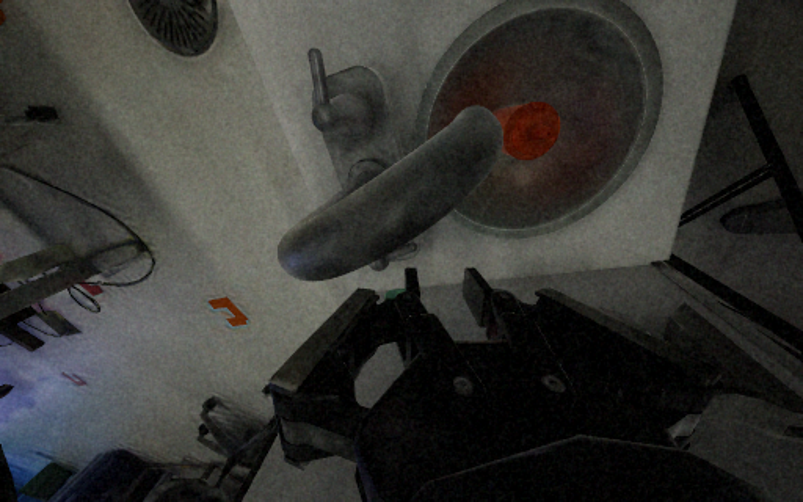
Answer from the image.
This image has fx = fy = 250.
I'm wondering how far the sink faucet at (356, 218) is from the faucet handle at (330, 120). I need it in centimetres.

Looks like 11 cm.

How long would the sink faucet at (356, 218) be if I held it up to a ruler? I need it in centimetres.

Estimated 8 cm.

Any idea how wide the sink faucet at (356, 218) is? I need it in centimetres.

About 2 cm across.

Need the farther of the sink faucet at (356, 218) and the faucet handle at (330, 120) from the camera.

Farther: the faucet handle

